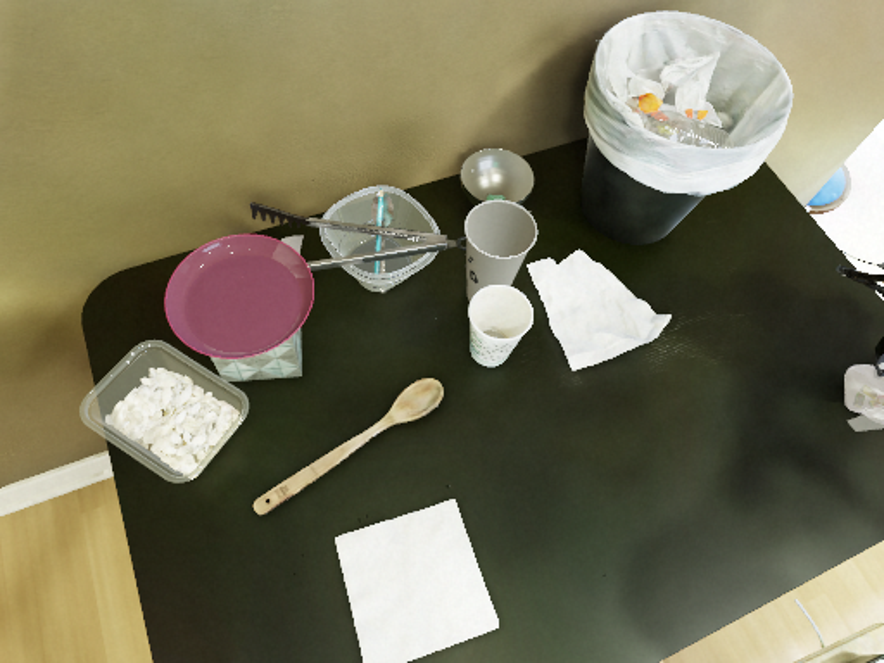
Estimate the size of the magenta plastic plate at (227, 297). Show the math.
Actual span ≈ 18.6 cm
Opposite edges: (164, 296), (313, 296)
Span in pixels = 313 - 164 = 149 px
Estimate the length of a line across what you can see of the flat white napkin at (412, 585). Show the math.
Actual span ≈ 16.5 cm
Opposite edges: (391, 520), (434, 652)
Span in pixels = √((434 - 391)² + (652 - 520)²) = 139 px
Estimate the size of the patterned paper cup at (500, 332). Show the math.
Actual span ≈ 12.0 cm
Opposite edges: (500, 285), (500, 364)
Span in pixels = 364 - 285 = 79 px
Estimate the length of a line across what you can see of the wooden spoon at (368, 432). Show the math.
Actual span ≈ 30.1 cm
Opposite edges: (254, 509), (440, 385)
Span in pixels = √((440 - 254)² + (509 - 385)²) = 224 px
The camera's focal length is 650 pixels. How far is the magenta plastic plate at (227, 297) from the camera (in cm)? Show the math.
Depth = focal length × actual span / span in pixels = 650 × 18.6 / 149 = 81.1 cm
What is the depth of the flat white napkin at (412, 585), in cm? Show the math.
Depth = focal length × actual span / span in pixels = 650 × 16.5 / 139 = 77.2 cm
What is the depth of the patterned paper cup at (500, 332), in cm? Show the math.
Depth = focal length × actual span / span in pixels = 650 × 12.0 / 79 = 98.7 cm
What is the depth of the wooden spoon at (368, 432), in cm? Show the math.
Depth = focal length × actual span / span in pixels = 650 × 30.1 / 224 = 87.3 cm
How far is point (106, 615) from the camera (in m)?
1.396
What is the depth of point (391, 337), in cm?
97.8
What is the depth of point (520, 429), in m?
0.923
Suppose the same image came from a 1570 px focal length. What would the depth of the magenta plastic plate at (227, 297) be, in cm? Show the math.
Depth = focal length × actual span / span in pixels = 1570 × 18.6 / 149 = 196.0 cm
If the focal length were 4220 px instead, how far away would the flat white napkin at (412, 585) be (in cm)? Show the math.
Depth = focal length × actual span / span in pixels = 4220 × 16.5 / 139 = 500.9 cm
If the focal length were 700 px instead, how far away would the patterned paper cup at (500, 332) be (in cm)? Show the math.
Depth = focal length × actual span / span in pixels = 700 × 12.0 / 79 = 106.3 cm
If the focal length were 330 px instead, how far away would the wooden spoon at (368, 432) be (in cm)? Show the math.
Depth = focal length × actual span / span in pixels = 330 × 30.1 / 224 = 44.3 cm
